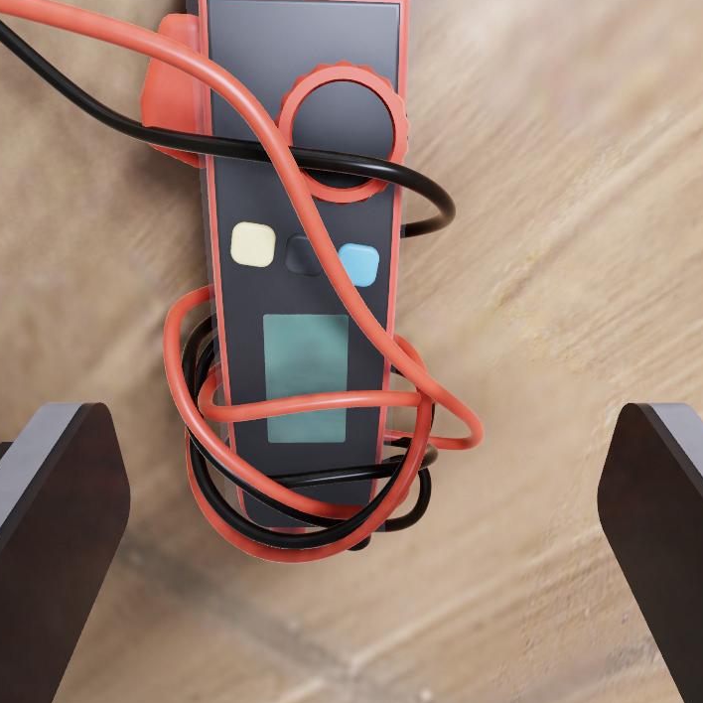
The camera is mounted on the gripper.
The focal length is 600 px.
The distance between the camera and the spot at pixel (432,410) comes out to 14.3 centimetres.
As the crow flies, the spot at pixel (572,646) to the spot at pixel (496,333) is 17.8 centimetres.
The distance separating the spot at pixel (256,673) and the spot at pixel (308,89) is roughly 26.6 centimetres.
